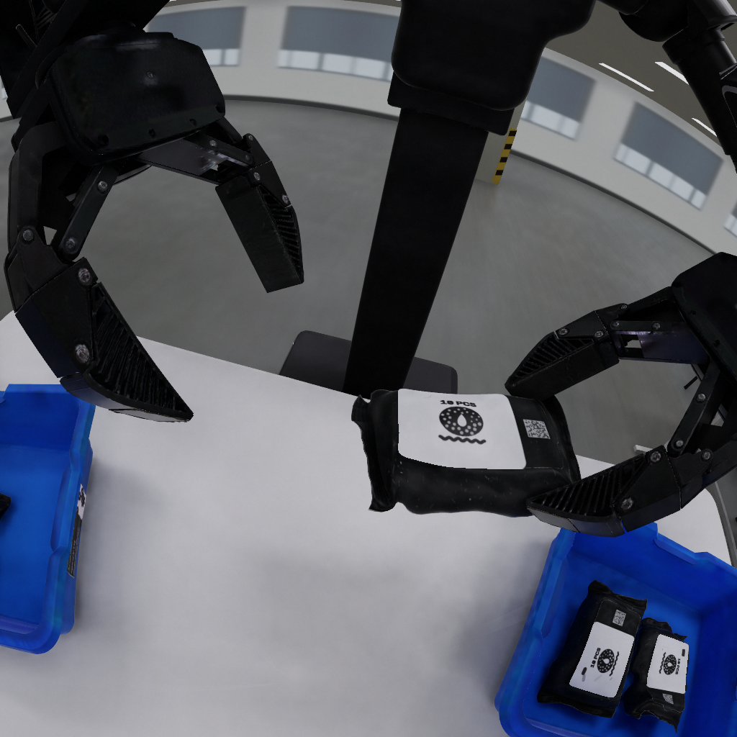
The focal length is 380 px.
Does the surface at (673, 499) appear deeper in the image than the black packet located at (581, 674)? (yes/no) No
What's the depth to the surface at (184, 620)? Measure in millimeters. Roughly 241 millimeters
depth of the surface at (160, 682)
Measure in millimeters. Roughly 196 millimeters
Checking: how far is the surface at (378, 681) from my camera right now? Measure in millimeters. Roughly 236 millimeters
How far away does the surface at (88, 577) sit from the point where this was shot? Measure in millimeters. Roughly 237 millimeters
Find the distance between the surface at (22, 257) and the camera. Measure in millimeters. Roughly 75 millimeters
